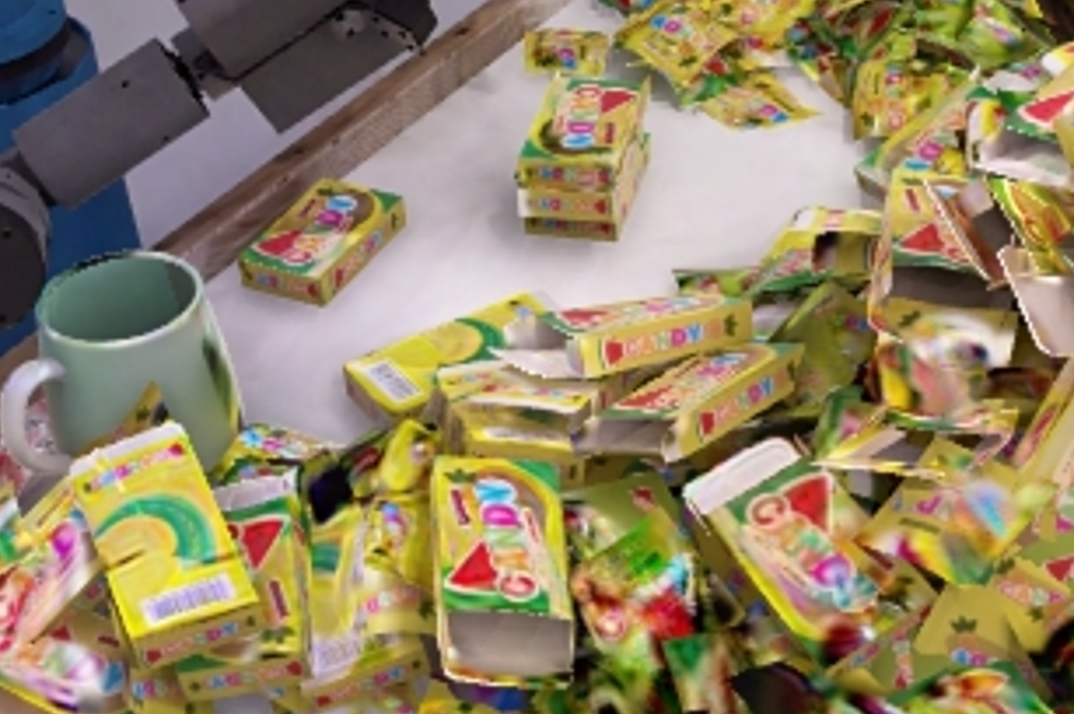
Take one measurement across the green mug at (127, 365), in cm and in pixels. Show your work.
True size ~ 9.4 cm
Edge pixels: (38, 358), (234, 374)
Size in pixels = sqrt((234 - 38)**2 + (374 - 358)**2) = 197 px
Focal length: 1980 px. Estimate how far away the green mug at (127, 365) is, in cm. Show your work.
Depth = focal length * true size / size in pixels = 1980 * 9.4 / 197 = 94.5 cm
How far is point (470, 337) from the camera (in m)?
1.05
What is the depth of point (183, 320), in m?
0.93
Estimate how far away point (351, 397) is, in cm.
103.9
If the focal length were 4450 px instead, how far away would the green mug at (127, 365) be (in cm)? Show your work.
Depth = focal length * true size / size in pixels = 4450 * 9.4 / 197 = 212.3 cm
